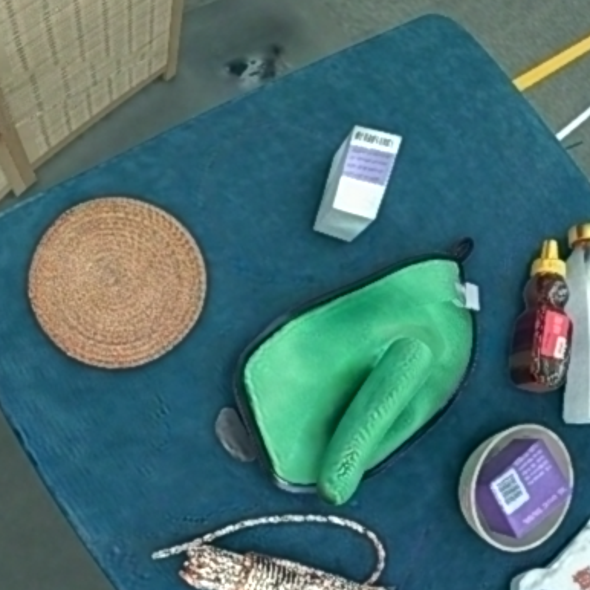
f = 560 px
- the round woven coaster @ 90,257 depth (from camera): 46.8 cm
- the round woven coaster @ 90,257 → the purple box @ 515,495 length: 42.7 cm
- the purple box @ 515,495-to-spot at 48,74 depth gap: 47.3 cm
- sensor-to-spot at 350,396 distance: 48.9 cm
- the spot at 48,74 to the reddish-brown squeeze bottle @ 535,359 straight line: 94.0 cm
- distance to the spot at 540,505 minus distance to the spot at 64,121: -66.4 cm
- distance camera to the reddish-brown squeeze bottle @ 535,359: 51.3 cm
